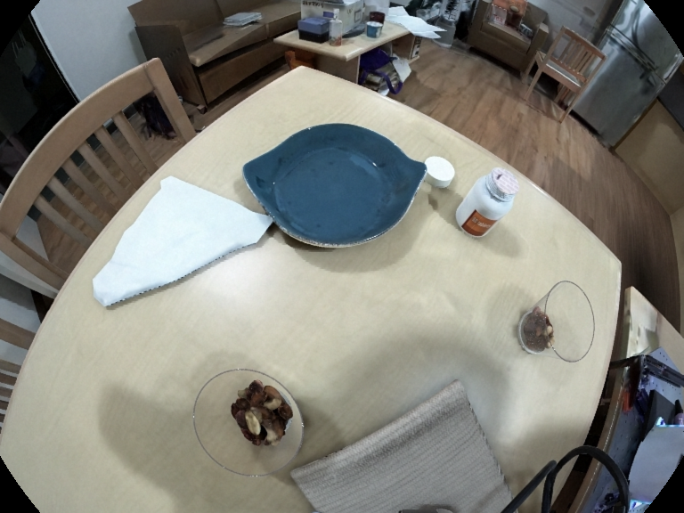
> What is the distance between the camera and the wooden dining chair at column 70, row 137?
It's roughly 28.5 cm from the lens.
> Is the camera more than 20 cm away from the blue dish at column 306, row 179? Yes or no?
Yes
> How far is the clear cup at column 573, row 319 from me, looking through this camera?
It's roughly 23.5 cm from the lens.
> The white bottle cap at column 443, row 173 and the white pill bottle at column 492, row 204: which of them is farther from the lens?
The white bottle cap.
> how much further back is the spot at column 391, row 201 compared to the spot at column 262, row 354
Around 6.4 cm, I think.
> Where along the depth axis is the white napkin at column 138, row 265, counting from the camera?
I'd estimate 27.3 cm.
